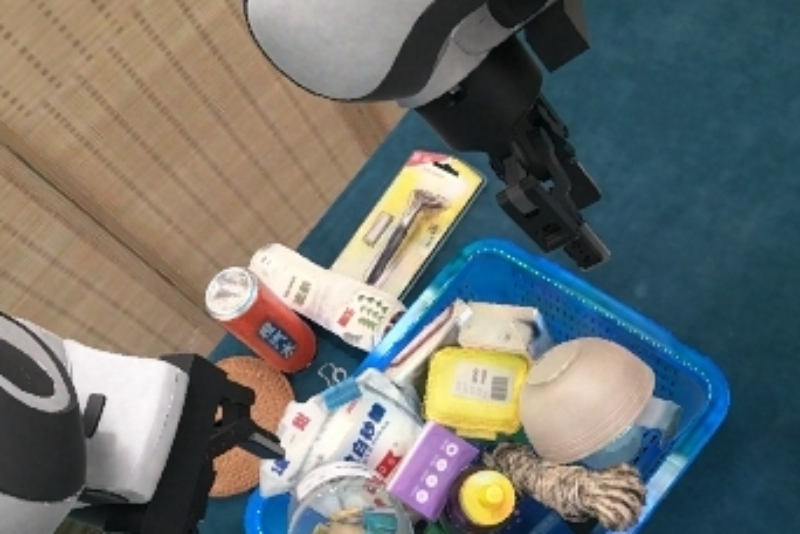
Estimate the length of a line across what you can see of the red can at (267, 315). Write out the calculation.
Real size ≈ 5.6 cm
Opposite edges: (242, 341), (282, 301)
Size in pixels = sqrt((282 - 242)^2 + (341 - 301)^2) = 57 px
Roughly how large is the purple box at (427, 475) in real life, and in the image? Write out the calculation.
Real size ≈ 6.7 cm
Opposite edges: (408, 505), (455, 433)
Size in pixels = sqrt((455 - 408)^2 + (505 - 433)^2) = 86 px
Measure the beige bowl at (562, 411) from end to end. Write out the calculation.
Real size ≈ 10.4 cm
Opposite edges: (532, 444), (626, 350)
Size in pixels = sqrt((626 - 532)^2 + (444 - 350)^2) = 133 px
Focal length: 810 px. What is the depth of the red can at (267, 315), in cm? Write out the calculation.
Distance from the camera = focal length * real size / size in pixels = 810 * 5.6 / 57 = 79.6 cm
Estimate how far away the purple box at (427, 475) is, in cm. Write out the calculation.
Distance from the camera = focal length * real size / size in pixels = 810 * 6.7 / 86 = 63.1 cm
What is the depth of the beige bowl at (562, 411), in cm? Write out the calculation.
Distance from the camera = focal length * real size / size in pixels = 810 * 10.4 / 133 = 63.3 cm
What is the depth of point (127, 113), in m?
1.310
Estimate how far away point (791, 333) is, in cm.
70.7
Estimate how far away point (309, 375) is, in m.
0.863
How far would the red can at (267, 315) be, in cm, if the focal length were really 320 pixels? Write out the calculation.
Distance from the camera = focal length * real size / size in pixels = 320 * 5.6 / 57 = 31.4 cm
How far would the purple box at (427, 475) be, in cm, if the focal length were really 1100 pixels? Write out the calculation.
Distance from the camera = focal length * real size / size in pixels = 1100 * 6.7 / 86 = 85.7 cm
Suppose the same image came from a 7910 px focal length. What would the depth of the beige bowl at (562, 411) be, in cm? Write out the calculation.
Distance from the camera = focal length * real size / size in pixels = 7910 * 10.4 / 133 = 618.5 cm
